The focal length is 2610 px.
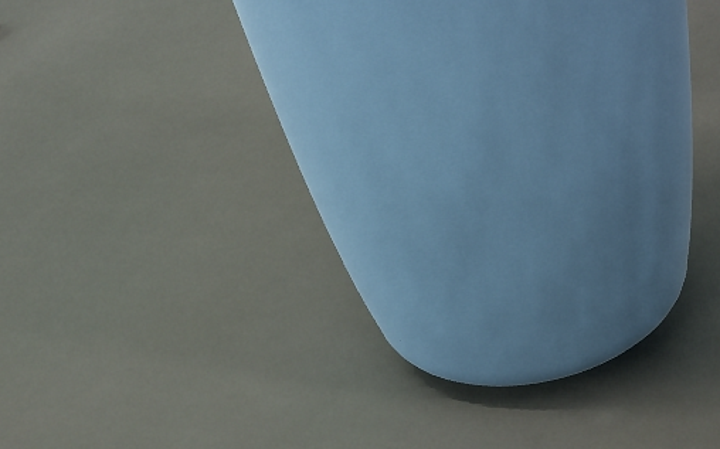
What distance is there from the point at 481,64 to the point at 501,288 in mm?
44

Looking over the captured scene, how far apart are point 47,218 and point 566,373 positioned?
0.140 m

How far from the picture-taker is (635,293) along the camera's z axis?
0.433 metres

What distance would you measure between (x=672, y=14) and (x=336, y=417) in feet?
0.305

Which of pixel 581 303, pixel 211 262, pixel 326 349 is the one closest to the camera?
pixel 581 303

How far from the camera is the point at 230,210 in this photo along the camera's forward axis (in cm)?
52.1

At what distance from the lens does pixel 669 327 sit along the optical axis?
45.2cm

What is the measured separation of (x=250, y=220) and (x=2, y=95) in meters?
0.097

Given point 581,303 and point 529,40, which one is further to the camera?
point 581,303

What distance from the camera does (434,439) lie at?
1.441 ft

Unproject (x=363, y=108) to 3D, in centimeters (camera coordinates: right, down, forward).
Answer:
(0.1, -1.8, 40.6)

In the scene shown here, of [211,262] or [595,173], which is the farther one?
[211,262]

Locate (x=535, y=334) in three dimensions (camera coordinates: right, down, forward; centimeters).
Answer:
(2.9, 1.8, 43.0)

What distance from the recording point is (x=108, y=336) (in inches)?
19.31

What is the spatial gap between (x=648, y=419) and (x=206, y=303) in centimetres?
10.0

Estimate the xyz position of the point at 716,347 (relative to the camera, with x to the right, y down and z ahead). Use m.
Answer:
(0.061, 0.021, 0.443)

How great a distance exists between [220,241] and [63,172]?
5.5 centimetres

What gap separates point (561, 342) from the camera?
43.2 cm

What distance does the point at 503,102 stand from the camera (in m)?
0.401

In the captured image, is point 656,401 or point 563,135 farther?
point 656,401

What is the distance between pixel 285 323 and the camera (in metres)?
0.480

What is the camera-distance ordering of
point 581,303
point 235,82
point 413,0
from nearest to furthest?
point 413,0 → point 581,303 → point 235,82

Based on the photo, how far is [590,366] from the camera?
43.9 cm
